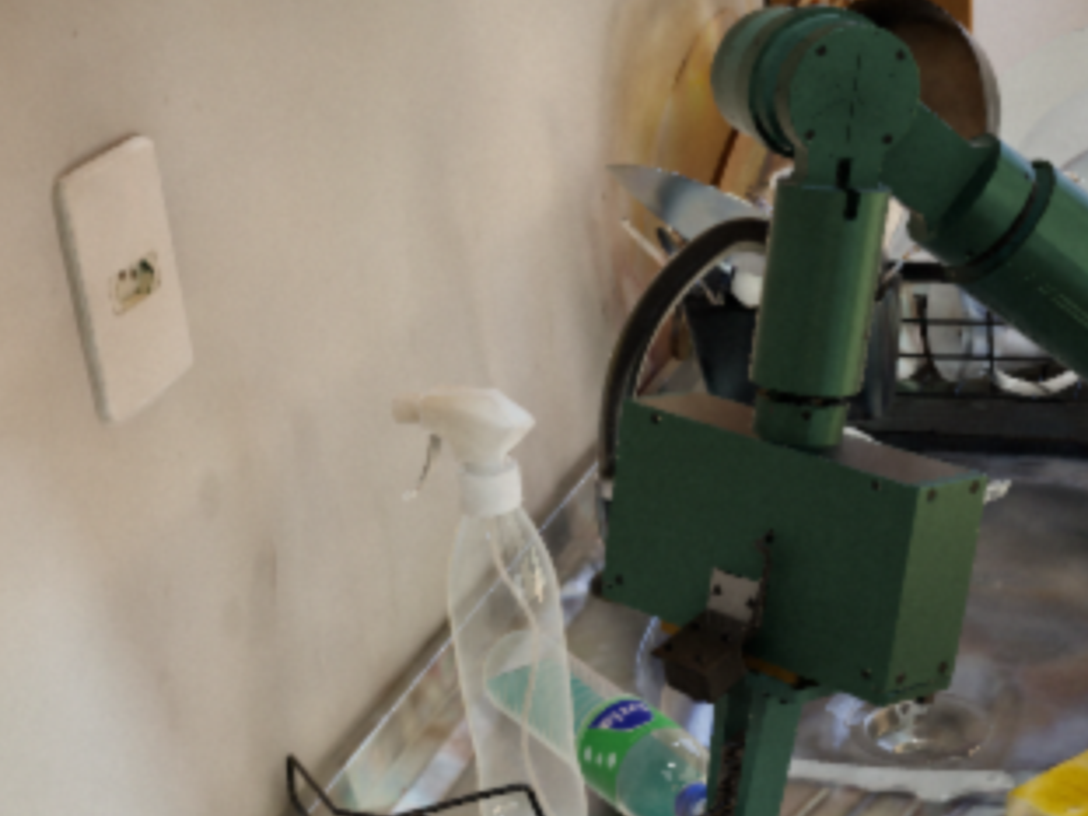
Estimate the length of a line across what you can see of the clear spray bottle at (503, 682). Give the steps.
Physical span ≈ 5.9 cm
Edge pixels: (461, 689), (570, 673)
Span in the image = √((570 - 461)² + (689 - 673)²) = 110 px
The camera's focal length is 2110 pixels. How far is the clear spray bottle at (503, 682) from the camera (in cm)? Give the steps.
Depth = focal length · physical span / span in the image = 2110 · 5.9 / 110 = 113.2 cm
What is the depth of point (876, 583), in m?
0.797
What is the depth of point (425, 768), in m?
1.256
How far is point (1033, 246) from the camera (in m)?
0.832
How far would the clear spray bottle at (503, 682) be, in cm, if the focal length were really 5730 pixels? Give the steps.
Depth = focal length · physical span / span in the image = 5730 · 5.9 / 110 = 307.3 cm
